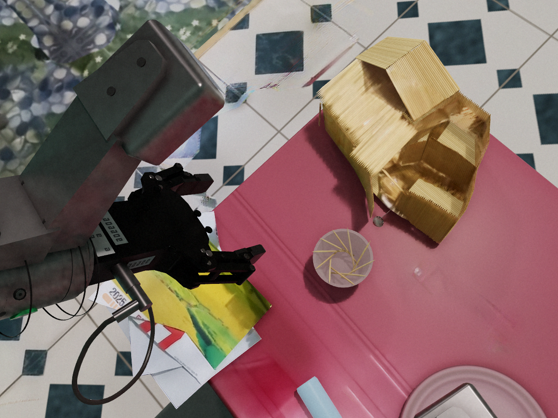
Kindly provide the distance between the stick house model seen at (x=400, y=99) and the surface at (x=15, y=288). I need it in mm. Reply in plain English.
Roughly 433 mm in a straight line.
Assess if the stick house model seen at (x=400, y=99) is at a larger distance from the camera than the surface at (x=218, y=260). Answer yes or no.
yes
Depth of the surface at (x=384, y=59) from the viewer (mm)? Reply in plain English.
Somewhere near 510 mm.
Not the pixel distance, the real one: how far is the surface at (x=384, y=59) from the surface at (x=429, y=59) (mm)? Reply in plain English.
48 mm or so.
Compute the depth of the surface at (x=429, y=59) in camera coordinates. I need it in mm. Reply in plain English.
About 505 mm from the camera.
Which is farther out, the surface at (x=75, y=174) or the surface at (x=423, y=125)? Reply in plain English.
Farther: the surface at (x=423, y=125)
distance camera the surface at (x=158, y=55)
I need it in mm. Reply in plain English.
191 mm or so.
